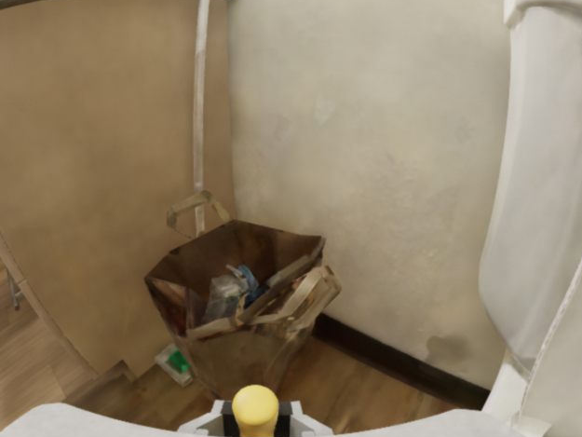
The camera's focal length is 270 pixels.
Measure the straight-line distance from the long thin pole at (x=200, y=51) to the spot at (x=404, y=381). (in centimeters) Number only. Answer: 87.8
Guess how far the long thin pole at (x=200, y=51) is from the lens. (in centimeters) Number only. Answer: 39.3
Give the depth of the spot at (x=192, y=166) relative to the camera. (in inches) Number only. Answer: 21.3
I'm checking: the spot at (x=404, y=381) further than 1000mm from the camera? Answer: Nope
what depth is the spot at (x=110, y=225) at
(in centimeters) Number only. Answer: 41.4
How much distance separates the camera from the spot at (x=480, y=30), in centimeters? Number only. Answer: 25.5
